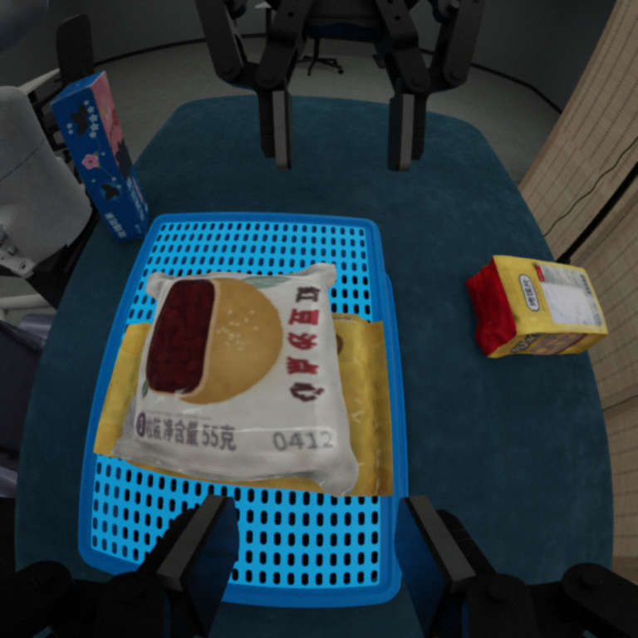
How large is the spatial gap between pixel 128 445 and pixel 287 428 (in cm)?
6.3

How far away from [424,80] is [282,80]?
61 millimetres

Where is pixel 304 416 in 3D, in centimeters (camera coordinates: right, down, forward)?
(-0.5, 3.3, 10.3)

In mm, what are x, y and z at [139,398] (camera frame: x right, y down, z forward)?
(-68, 30, 104)

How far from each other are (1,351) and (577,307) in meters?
0.79

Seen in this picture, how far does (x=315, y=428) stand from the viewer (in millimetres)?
102

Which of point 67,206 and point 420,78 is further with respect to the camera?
point 67,206

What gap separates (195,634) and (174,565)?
22 millimetres

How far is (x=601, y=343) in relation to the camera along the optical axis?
0.74 meters

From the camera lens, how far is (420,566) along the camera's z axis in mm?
54

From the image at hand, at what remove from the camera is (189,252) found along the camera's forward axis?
0.735ft

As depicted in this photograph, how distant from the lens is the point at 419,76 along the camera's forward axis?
0.10 meters

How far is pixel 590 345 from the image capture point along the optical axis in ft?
0.98

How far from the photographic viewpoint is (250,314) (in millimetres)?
118

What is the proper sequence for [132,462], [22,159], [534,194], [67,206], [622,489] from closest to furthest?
[132,462]
[22,159]
[67,206]
[622,489]
[534,194]

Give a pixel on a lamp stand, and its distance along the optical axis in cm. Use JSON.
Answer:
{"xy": [614, 200], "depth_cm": 47.2}

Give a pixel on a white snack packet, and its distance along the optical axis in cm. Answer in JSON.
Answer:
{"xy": [281, 401], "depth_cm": 10.4}

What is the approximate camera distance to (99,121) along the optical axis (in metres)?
0.21

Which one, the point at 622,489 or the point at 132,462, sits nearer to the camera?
the point at 132,462
